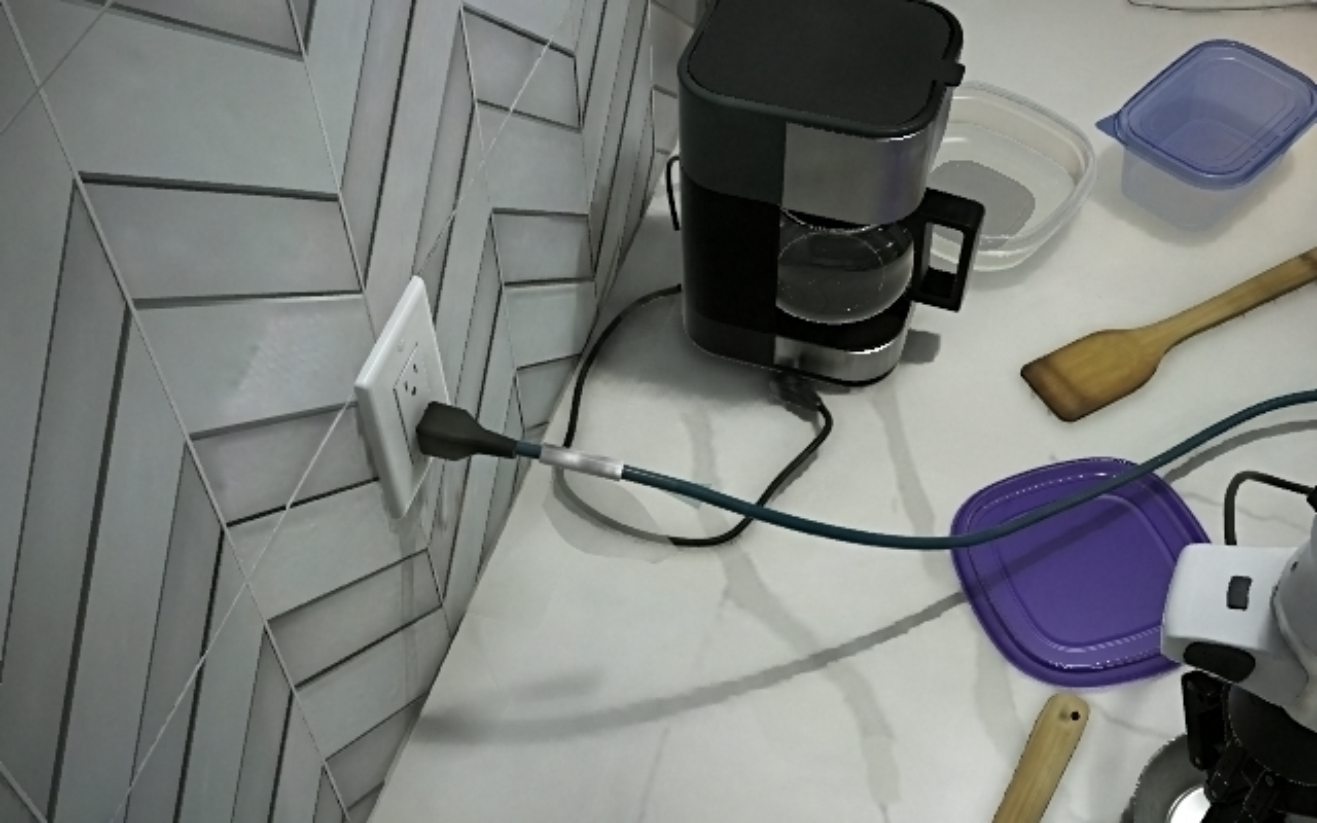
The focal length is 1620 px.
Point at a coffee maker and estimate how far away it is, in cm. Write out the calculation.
Position in the image: (832, 91)
Endpoints: (679, 151), (921, 201)
Span in pixels = √((921 − 679)² + (201 − 151)²) = 247 px
True span ≈ 16.4 cm
Distance from the camera = focal length × true span / span in pixels = 1620 × 16.4 / 247 = 107.6 cm
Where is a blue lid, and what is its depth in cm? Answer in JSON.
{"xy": [1231, 99], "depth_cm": 128.3}
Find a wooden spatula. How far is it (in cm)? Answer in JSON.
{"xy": [1066, 369], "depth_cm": 119.8}
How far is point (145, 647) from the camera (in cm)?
67.9
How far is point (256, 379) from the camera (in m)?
0.722
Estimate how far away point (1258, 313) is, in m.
1.234
